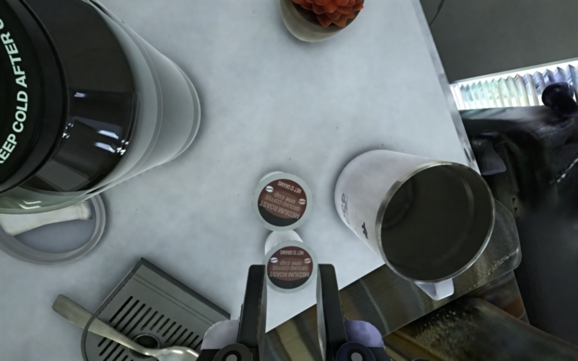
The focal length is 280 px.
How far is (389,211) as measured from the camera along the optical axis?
0.939 feet

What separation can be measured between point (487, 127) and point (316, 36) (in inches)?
23.23

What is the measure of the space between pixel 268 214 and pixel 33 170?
15.8 centimetres

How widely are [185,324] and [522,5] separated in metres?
0.773

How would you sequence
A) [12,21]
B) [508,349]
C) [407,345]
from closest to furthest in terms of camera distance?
1. [12,21]
2. [508,349]
3. [407,345]

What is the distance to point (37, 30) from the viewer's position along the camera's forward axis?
72 mm

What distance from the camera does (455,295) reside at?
1.281ft

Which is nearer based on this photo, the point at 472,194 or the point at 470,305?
the point at 472,194

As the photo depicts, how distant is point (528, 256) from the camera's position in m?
0.594

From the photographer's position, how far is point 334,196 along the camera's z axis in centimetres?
27.3

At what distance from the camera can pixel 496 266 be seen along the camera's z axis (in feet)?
1.267

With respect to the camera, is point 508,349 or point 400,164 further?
point 508,349

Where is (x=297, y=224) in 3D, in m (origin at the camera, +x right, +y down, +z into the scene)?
(0.007, 0.037, 0.230)

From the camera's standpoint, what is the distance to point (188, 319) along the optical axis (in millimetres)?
255

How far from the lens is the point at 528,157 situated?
1.774 feet

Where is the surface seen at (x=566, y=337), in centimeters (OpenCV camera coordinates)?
(65.1, 36.8, 64.9)

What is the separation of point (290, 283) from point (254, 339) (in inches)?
6.02
